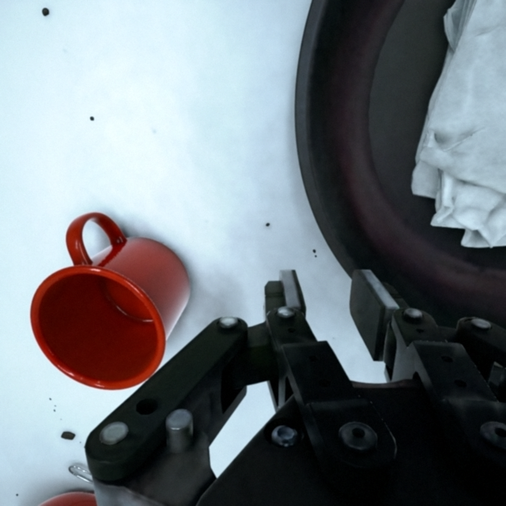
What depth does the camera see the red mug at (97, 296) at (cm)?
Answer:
Around 32.3 cm.
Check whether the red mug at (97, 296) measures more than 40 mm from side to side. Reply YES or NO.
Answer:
YES
